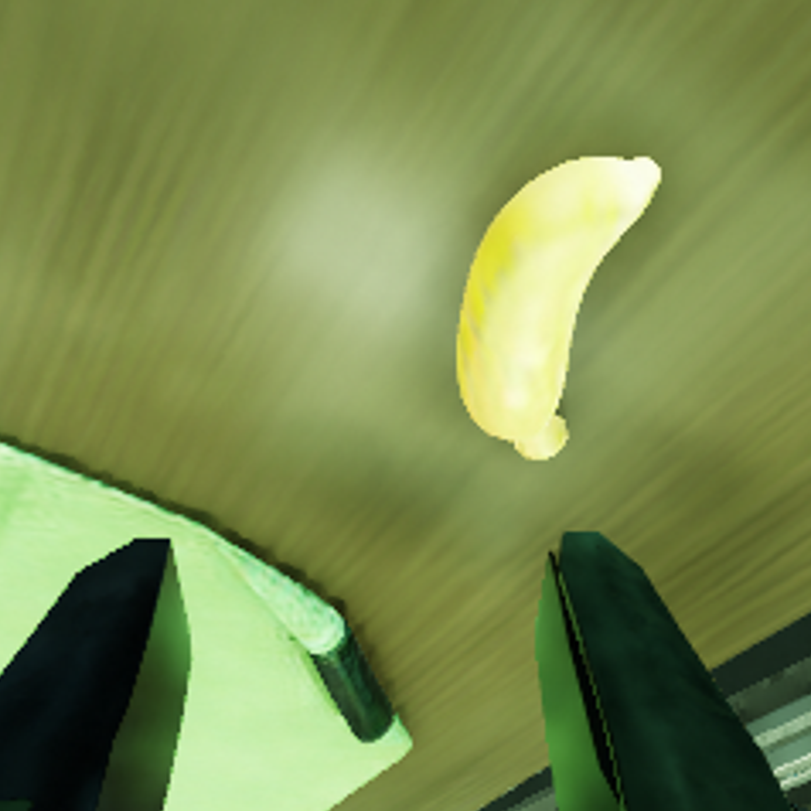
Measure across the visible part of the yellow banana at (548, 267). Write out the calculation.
True size ~ 5.2 cm
Opposite edges: (489, 432), (589, 157)
Apparent size = sqrt((589 - 489)**2 + (432 - 157)**2) = 293 px
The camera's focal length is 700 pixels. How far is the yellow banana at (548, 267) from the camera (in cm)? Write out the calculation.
Depth = focal length * true size / apparent size = 700 * 5.2 / 293 = 12.4 cm
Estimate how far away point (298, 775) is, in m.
0.25
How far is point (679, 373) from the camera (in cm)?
14.3
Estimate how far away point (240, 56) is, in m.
0.11
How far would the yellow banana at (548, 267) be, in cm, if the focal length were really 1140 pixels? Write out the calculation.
Depth = focal length * true size / apparent size = 1140 * 5.2 / 293 = 20.2 cm
